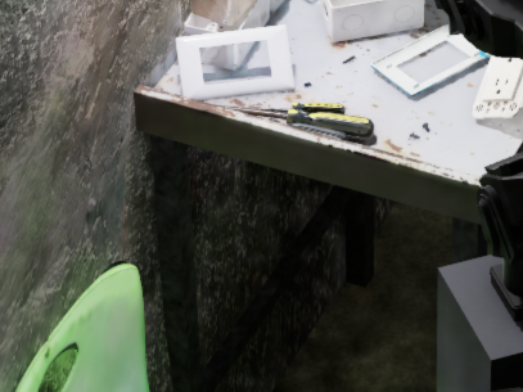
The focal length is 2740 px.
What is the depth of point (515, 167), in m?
2.56
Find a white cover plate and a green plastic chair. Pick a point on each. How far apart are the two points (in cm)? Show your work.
White cover plate: at (184, 45), depth ~ 289.7 cm
Green plastic chair: at (116, 366), depth ~ 289.7 cm
Difference in the image plane ~ 34.7 cm
Depth difference = 289.7 - 289.7 = 0.0 cm
Total distance = sqrt(difference in the image plane**2 + depth difference**2) = sqrt(34.7**2 + 0.0**2) = 34.7 cm
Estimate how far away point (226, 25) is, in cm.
292.7
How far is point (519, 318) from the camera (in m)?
2.64
